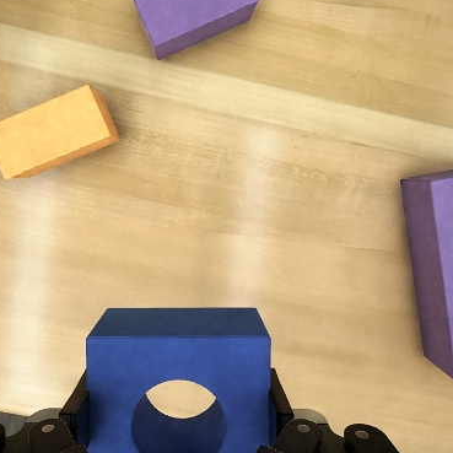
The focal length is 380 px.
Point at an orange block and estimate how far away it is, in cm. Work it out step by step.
Pixel: (49, 133)
Edge pixels: (38, 104), (63, 163)
Size in the image = √((63 − 38)² + (163 − 104)²) = 64 px
Actual size ≈ 4.5 cm
Distance = focal length × actual size ÷ size in the image = 380 × 4.5 ÷ 64 = 26.7 cm
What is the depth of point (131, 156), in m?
0.29
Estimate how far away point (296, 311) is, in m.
0.30
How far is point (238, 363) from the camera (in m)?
0.15
